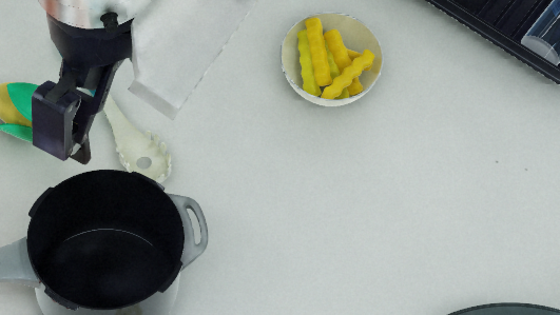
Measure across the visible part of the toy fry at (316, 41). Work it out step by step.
True size ≈ 5.5 cm
Edges: (312, 18), (324, 85)
Size in pixels = sqrt((324 - 312)^2 + (85 - 18)^2) = 68 px
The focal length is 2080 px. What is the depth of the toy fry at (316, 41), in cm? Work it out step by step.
Distance from the camera = focal length * true size / size in pixels = 2080 * 5.5 / 68 = 168.2 cm
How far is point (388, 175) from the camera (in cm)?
164.9
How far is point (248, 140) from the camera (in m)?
1.658
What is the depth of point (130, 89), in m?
1.341
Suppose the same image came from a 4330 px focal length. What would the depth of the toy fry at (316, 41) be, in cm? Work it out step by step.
Distance from the camera = focal length * true size / size in pixels = 4330 * 5.5 / 68 = 350.2 cm
